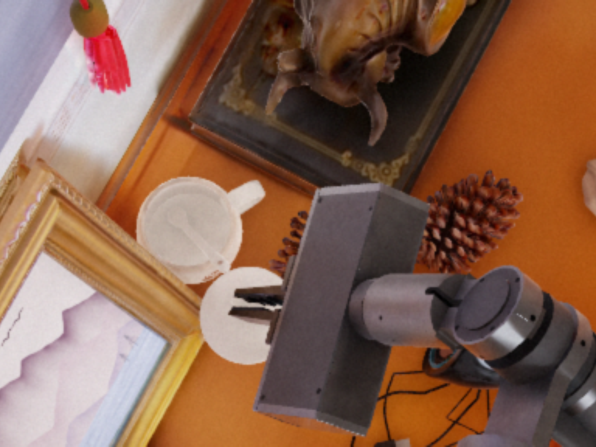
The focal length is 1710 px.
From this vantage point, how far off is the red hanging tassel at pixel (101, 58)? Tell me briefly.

1.07 metres.

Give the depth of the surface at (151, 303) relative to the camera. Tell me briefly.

About 1.33 metres from the camera.

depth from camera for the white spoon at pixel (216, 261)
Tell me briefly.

1.39 metres or so.

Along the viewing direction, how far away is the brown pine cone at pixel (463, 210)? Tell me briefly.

About 1.43 metres.

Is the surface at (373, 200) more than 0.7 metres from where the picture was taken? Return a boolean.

True

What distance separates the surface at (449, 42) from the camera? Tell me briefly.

Maybe 1.45 metres.

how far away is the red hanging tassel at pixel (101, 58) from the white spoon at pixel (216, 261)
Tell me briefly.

Roughly 0.35 metres in a straight line.

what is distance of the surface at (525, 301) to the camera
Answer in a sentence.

It's about 1.00 metres away.

